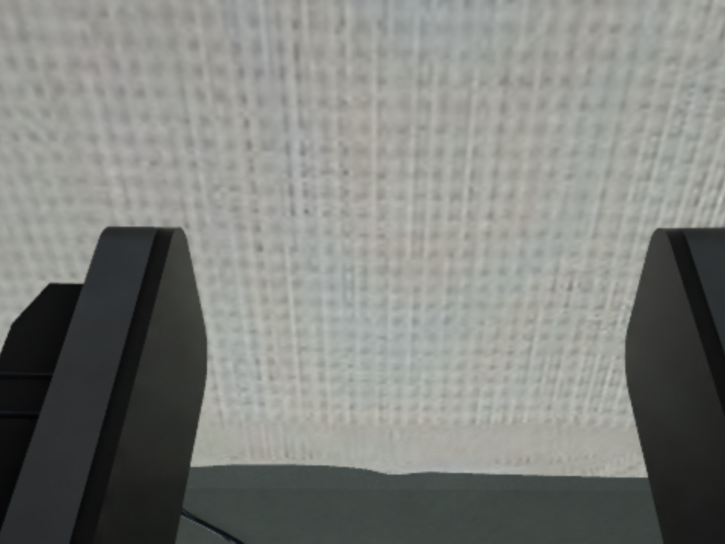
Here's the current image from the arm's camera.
In this picture, how far from the camera is pixel (169, 520)?
=> ~8.9 centimetres
Figure out whether pixel (355, 171) or pixel (567, 428) is nearer the camera.
=> Pixel (355, 171)
Of pixel (592, 469) and pixel (311, 262), is the latter farther from the camera? (yes/no)
=> No
How far away does pixel (171, 8) sit from the point where this was shot?
=> ~36.2 centimetres
how far away is pixel (171, 8) from pixel (355, 171)
=> ~10.2 centimetres
What depth does the camera see pixel (79, 85) at?
=> ~38.7 centimetres
Give me the direct distance from pixel (169, 520) to pixel (592, 469).
=> ~51.1 centimetres
